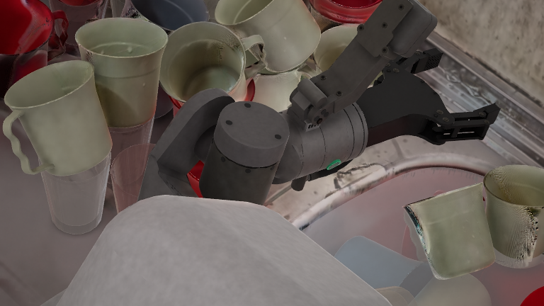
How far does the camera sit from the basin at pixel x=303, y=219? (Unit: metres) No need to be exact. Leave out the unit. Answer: 1.6
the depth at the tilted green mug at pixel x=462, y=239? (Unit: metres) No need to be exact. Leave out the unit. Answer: 1.6
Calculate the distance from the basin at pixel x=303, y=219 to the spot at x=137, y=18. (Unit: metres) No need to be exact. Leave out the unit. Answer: 0.3
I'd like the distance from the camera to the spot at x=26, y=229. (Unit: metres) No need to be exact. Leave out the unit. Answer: 1.6
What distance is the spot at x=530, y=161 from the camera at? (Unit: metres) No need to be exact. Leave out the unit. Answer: 1.7
